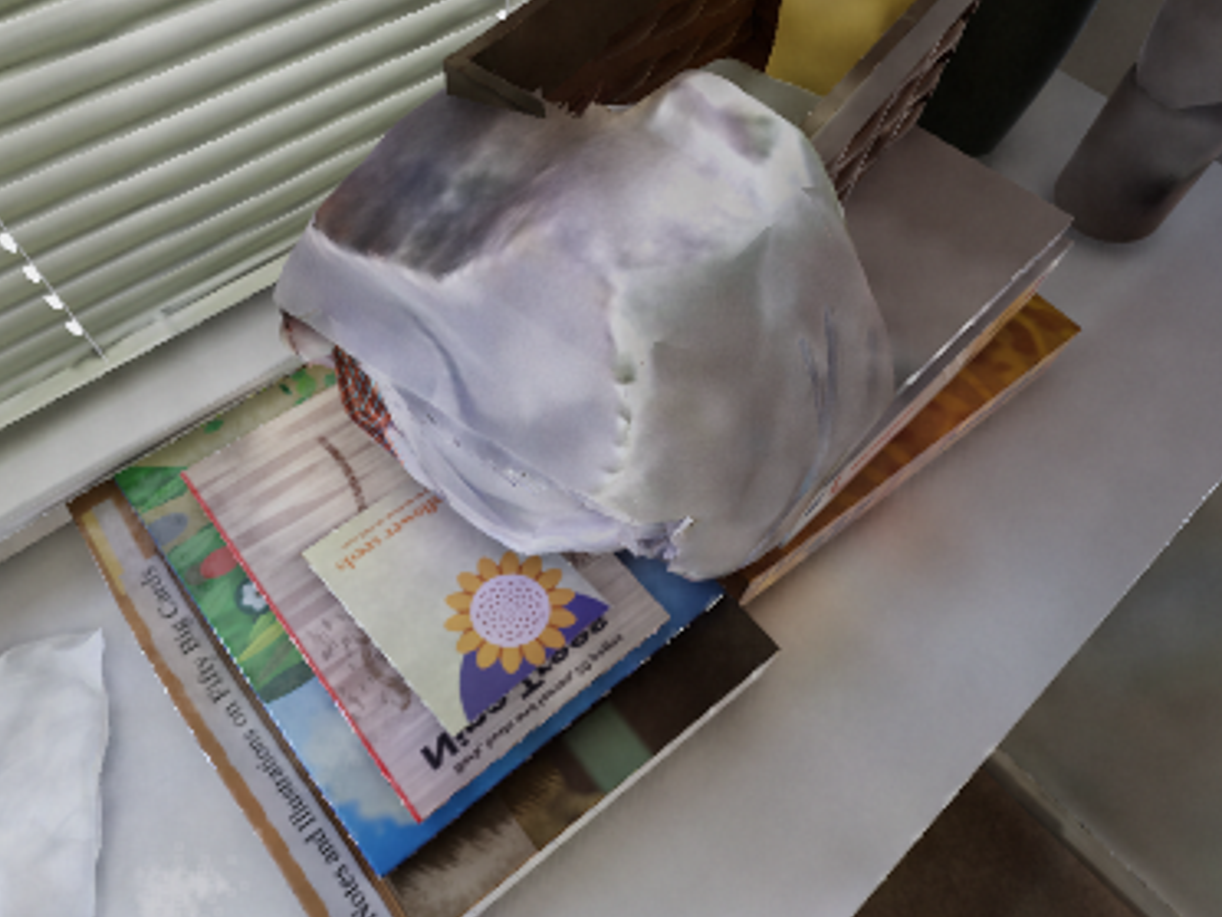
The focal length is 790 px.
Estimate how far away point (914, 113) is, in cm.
48.3
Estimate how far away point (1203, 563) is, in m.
0.908
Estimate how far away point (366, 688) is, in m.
0.372
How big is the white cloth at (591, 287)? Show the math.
True span ≈ 23.8 cm
Edges: (408, 111), (812, 499)
Span in pixels = √((812 − 408)² + (499 − 111)²) = 560 px
